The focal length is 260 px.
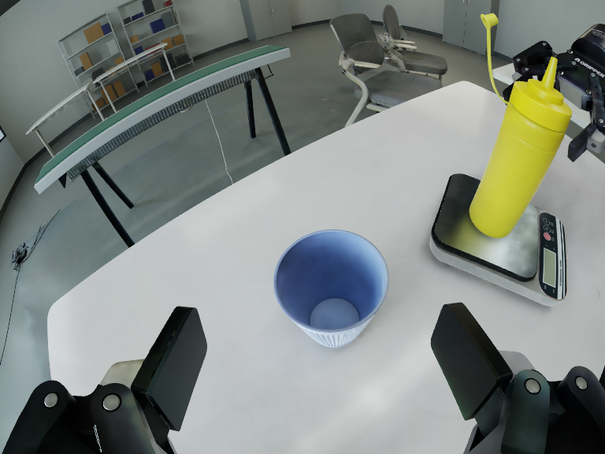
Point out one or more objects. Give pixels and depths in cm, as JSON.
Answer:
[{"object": "chair", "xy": [407, 85], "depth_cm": 126.1}, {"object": "blue cup", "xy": [354, 280], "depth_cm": 24.1}, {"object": "yellow squeeze bottle", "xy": [512, 158], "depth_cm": 18.1}]

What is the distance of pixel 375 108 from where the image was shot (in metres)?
1.21

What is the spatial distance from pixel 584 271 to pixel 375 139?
0.43 m

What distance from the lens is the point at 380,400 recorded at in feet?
0.68

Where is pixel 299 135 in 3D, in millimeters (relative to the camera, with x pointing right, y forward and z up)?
(-20, 1851, 662)

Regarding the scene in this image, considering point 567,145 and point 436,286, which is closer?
point 436,286

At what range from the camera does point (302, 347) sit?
25.2 cm

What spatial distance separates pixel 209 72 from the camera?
3.685 feet

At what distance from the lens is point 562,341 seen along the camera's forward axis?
0.19 metres

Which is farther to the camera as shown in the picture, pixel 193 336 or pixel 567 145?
pixel 567 145

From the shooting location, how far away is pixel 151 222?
150.4cm

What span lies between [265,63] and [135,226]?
4.223 ft

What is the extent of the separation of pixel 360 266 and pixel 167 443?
194mm

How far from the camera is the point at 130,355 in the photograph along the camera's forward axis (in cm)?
25.8

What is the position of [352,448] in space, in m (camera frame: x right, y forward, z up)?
(0.046, 0.180, -0.202)

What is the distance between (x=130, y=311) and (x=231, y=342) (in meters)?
0.16

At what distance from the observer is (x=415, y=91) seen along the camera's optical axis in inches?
47.30

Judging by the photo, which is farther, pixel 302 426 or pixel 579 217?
pixel 579 217
